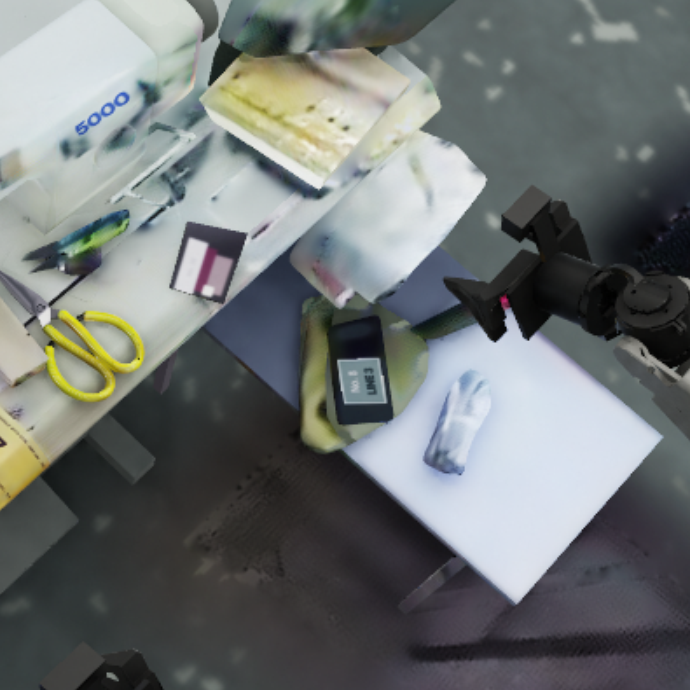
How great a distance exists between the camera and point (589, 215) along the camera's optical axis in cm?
251.8

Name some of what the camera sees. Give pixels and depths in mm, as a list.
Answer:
- white sewing machine (21, 151): 1155 mm
- thread snips (75, 255): 1349 mm
- black phone (351, 374): 1649 mm

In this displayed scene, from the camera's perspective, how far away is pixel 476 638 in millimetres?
2088

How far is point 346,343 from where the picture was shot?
65.49 inches

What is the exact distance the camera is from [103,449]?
204.0 cm

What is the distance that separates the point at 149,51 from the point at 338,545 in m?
1.096

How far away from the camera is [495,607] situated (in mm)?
2120

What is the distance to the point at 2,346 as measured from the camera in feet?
4.189

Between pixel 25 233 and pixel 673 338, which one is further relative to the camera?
pixel 25 233

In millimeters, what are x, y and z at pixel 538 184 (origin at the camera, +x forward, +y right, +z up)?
(2522, 395, 327)

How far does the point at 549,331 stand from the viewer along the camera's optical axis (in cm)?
238.0

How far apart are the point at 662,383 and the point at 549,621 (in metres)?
1.170

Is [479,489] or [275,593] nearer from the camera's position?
[479,489]

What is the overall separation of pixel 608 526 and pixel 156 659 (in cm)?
84.5

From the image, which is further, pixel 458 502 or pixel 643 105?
pixel 643 105

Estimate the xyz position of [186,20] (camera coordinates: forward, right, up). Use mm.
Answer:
(1246, -161, 328)

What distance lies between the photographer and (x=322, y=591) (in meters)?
2.061

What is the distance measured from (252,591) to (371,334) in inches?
22.96
